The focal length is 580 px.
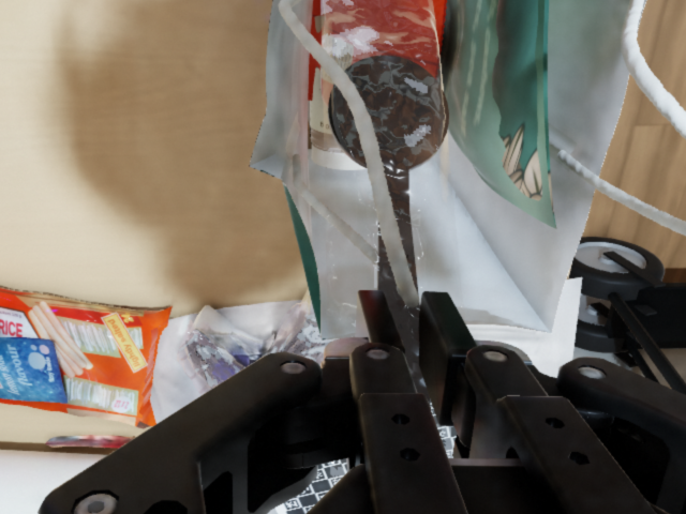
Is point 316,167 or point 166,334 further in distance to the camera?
point 166,334

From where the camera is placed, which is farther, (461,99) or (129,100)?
(129,100)

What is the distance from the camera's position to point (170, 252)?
1.745ft

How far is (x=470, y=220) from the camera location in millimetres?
373

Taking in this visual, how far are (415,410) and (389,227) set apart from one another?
0.046 meters

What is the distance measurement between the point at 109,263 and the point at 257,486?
1.532ft

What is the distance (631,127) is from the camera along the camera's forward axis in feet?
4.294

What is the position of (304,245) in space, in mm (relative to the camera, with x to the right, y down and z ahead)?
(-16, -5, 242)

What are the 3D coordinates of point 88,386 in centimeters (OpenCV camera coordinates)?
(-25.8, 13.1, 57.2)

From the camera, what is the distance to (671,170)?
4.462ft

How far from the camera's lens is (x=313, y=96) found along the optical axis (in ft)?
1.352

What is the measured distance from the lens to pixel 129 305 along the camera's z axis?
0.556 metres

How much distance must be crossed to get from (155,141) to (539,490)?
18.05 inches

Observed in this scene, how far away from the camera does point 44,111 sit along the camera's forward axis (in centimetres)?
46.8

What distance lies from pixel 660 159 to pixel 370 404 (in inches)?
57.30

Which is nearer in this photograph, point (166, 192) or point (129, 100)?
point (129, 100)

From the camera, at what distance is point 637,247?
1361 mm
